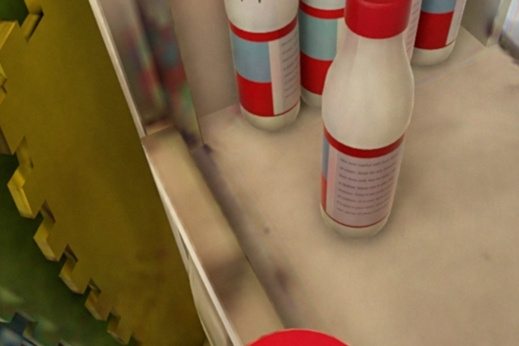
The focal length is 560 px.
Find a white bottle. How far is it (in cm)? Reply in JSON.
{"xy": [368, 111], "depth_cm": 23.2}
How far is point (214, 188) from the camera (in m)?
0.346
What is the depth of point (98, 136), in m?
0.418
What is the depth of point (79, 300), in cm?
49.6
